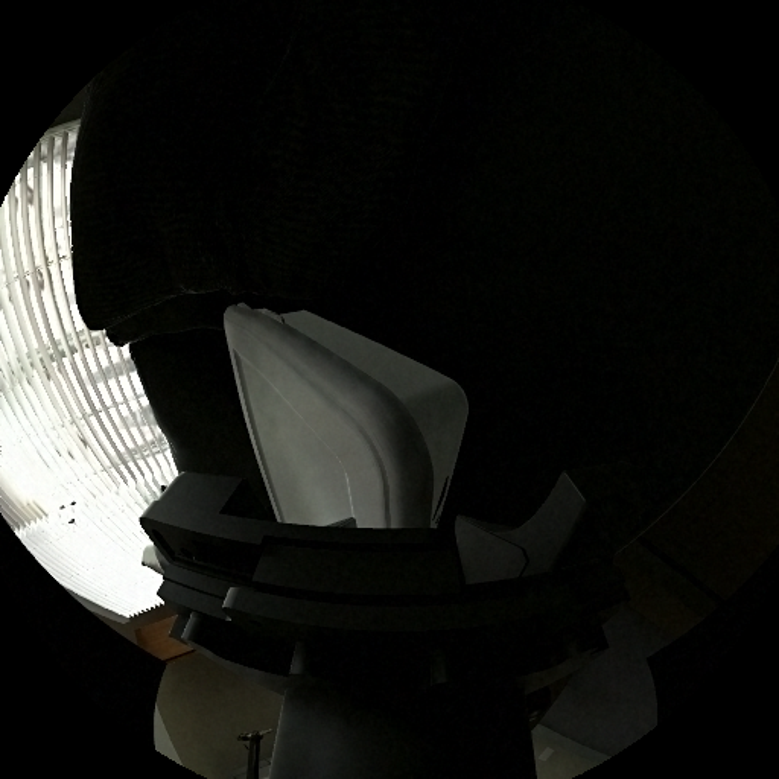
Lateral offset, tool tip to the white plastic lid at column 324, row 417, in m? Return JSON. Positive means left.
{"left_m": 0.050}
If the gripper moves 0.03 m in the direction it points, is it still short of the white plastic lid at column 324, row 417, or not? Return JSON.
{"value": true}
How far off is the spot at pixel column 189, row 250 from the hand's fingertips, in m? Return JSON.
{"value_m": 0.316}
